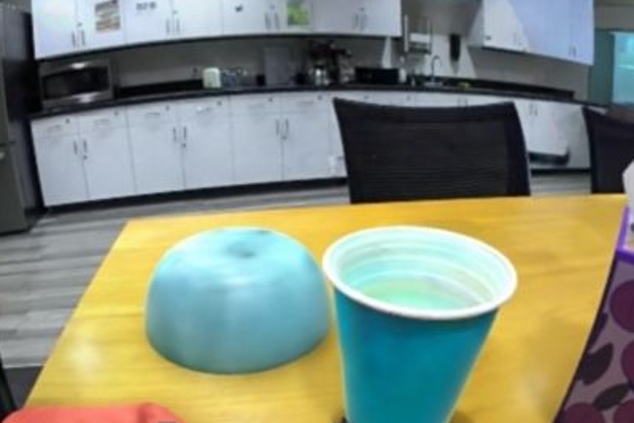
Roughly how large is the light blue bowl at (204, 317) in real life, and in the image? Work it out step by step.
Physical size ≈ 15.3 cm
Opposite edges: (144, 301), (331, 301)
Apparent size = 331 - 144 = 187 px
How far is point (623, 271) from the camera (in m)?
0.167
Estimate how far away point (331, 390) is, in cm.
28.2
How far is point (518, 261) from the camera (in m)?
0.444
